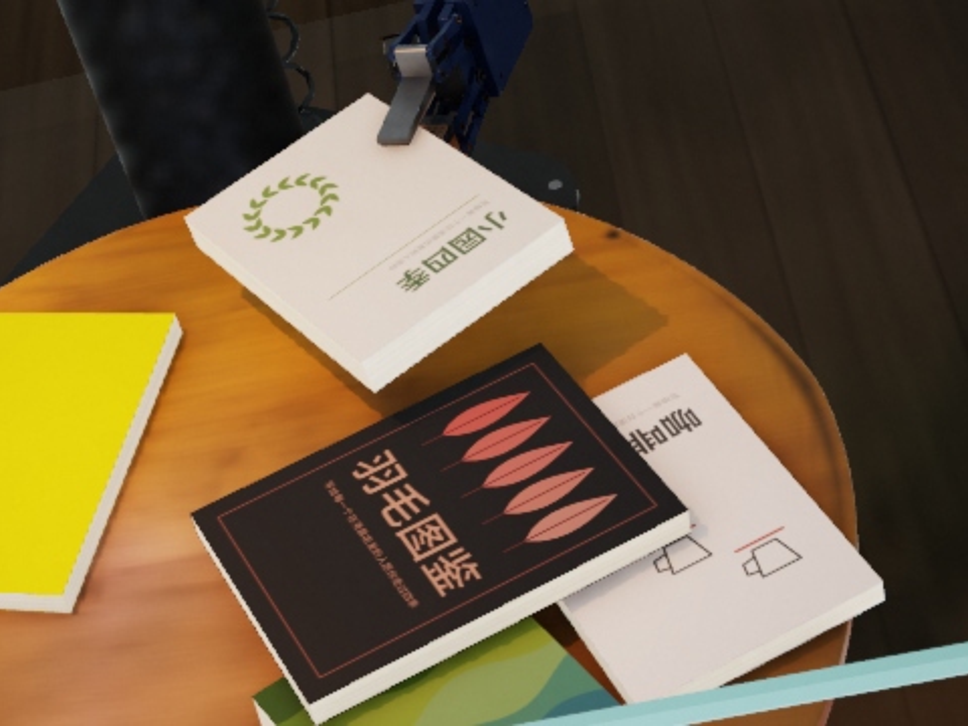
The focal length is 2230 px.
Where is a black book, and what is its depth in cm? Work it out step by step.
Position in the image: (396, 507)
Edges: (251, 620), (619, 431)
Span in the image = sqrt((619 - 251)**2 + (620 - 431)**2) = 414 px
Physical span ~ 23.6 cm
Distance from the camera = focal length * physical span / span in the image = 2230 * 23.6 / 414 = 127.1 cm
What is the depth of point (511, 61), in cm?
152.3
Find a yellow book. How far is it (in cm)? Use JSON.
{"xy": [45, 428], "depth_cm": 140.7}
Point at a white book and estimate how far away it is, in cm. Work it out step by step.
Position in the image: (299, 226)
Edges: (274, 308), (477, 163)
Span in the image = sqrt((477 - 274)**2 + (308 - 163)**2) = 249 px
Physical span ~ 15.5 cm
Distance from the camera = focal length * physical span / span in the image = 2230 * 15.5 / 249 = 138.8 cm
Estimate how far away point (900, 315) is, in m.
2.354
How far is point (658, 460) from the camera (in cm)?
127.3
